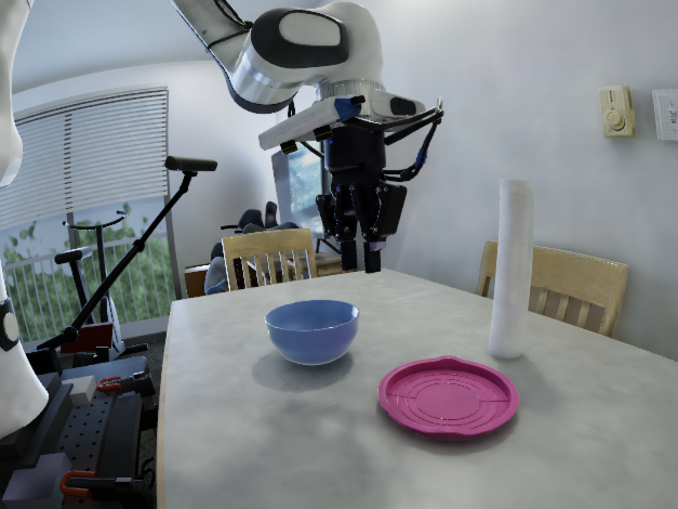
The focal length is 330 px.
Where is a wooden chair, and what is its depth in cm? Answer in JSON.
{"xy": [586, 285], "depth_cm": 60.2}
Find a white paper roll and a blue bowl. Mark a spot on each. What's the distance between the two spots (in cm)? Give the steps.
White paper roll: at (520, 207), depth: about 41.7 cm
Blue bowl: at (335, 322), depth: about 57.9 cm
Offset in the image plane: about 32.0 cm
Depth offset = 57.9 - 41.7 = 16.2 cm
Total distance = sqrt(offset in the image plane^2 + depth offset^2) = sqrt(32.0^2 + 16.2^2) = 35.9 cm
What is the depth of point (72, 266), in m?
1.326
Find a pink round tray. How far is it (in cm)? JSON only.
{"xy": [453, 391], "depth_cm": 40.7}
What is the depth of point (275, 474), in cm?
28.0
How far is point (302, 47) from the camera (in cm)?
26.6
